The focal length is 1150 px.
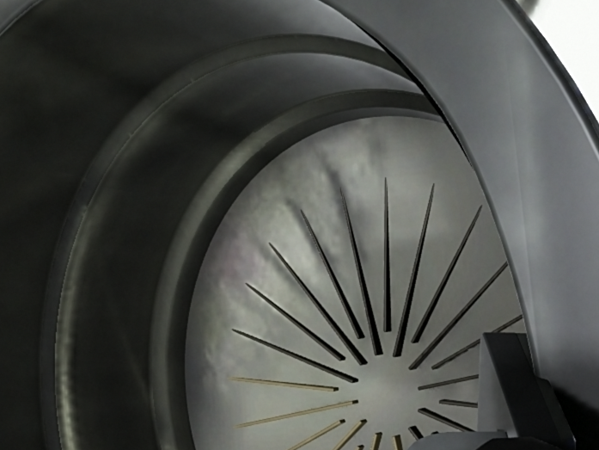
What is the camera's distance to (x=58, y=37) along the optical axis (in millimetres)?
223

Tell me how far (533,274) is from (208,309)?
0.148m

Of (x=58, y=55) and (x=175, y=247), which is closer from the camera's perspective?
(x=58, y=55)

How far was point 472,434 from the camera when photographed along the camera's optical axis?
13.9cm

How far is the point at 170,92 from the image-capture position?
24.3 cm

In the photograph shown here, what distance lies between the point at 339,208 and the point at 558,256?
0.119 metres

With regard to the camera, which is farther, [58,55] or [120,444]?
[120,444]

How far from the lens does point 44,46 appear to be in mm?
225

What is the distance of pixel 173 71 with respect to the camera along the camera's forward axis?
9.46 inches

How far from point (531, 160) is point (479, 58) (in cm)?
1.6

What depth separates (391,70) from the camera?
0.208 metres

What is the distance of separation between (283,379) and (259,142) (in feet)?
0.183

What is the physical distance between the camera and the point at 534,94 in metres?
0.147

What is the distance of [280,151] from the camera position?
0.269 metres

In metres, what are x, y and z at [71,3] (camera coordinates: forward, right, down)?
(0.214, -0.041, -0.040)

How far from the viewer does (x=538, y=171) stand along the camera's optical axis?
0.147 meters

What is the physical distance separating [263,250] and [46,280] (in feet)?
0.164

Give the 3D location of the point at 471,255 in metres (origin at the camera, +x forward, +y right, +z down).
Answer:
(0.240, 0.036, 0.006)

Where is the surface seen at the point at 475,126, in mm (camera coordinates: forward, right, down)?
(153, 23, -13)

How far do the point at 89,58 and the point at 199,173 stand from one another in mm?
49
